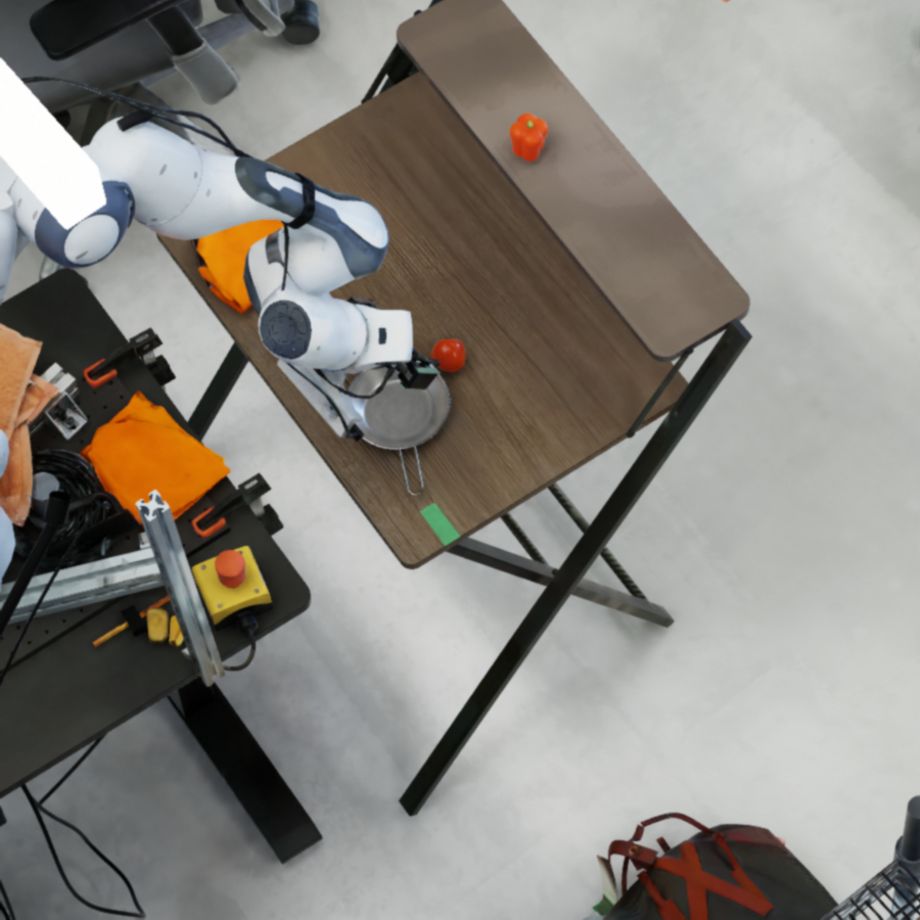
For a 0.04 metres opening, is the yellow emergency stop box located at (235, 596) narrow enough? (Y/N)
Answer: N
